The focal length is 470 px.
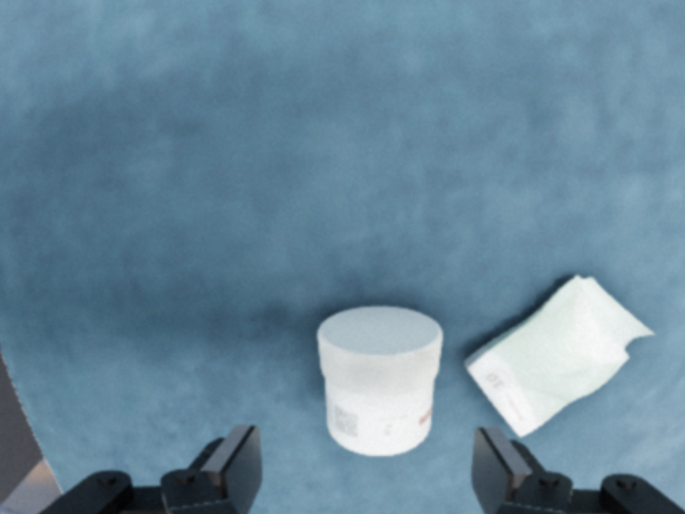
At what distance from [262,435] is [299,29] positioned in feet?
0.689

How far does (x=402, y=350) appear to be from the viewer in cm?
17.7

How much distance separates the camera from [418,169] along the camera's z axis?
0.686 feet

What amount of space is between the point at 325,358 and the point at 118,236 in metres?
0.126

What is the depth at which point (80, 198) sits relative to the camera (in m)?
0.220

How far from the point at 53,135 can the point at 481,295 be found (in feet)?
0.782

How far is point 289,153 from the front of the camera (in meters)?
0.210

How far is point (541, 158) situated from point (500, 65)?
48 millimetres

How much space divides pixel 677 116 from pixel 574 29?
7.3 cm

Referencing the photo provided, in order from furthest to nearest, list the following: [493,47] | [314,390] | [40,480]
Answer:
[40,480] → [314,390] → [493,47]

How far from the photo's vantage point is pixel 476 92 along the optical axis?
19.9 cm

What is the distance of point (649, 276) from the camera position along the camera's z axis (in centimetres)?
21.4

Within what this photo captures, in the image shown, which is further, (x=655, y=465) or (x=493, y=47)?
(x=655, y=465)

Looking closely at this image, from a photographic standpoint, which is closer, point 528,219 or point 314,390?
point 528,219

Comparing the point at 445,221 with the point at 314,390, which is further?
the point at 314,390

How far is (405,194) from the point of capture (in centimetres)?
21.2

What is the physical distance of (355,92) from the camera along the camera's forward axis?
0.203 m

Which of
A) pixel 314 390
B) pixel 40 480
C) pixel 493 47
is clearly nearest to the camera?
pixel 493 47

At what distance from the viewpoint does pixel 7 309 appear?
0.238 meters

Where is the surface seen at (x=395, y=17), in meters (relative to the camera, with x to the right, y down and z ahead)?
(0.023, -0.109, 0.194)

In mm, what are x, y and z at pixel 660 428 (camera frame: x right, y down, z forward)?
(201, 108, 235)

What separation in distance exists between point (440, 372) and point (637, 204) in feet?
0.445

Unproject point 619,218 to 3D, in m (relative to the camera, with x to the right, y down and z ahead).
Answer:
(0.140, -0.021, 0.208)
